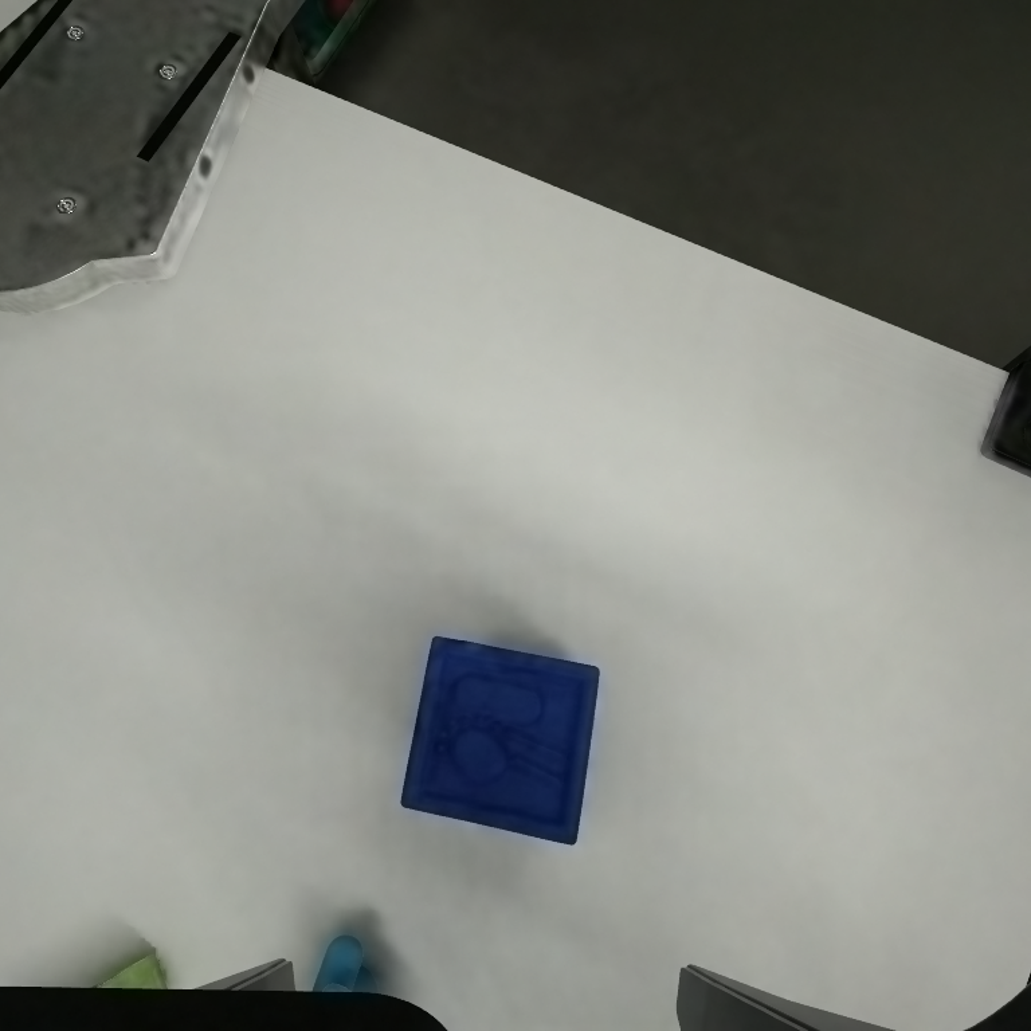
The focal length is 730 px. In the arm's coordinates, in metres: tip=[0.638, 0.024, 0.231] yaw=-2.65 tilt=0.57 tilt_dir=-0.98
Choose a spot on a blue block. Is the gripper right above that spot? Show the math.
Blue block: pixel (525, 773)
Going straight down, the gripper lands at: (510, 832)
Error right in the image ≈ 0.008 m
Error up in the image ≈ 0.032 m
Image right, in the arm's axes = (cos(yaw), sin(yaw)) = (cos(-2.65), sin(-2.65)) = (-0.882, -0.472)
Image up, in the arm's axes = (-sin(yaw), cos(yaw)) = (0.472, -0.882)
Move = error right × image right + error up × image up = 0.008 × (-0.882, -0.472) + 0.032 × (0.472, -0.882) = (0.008, -0.032) m
Goal = tip + move = (0.638, 0.024) + (0.008, -0.032) = (0.646, -0.008) m
Distance to move = √(0.008² + (-0.032)²) = 0.033 m
Lined up (within 0.02 m)? 0.033 ≥ 0.02, so no
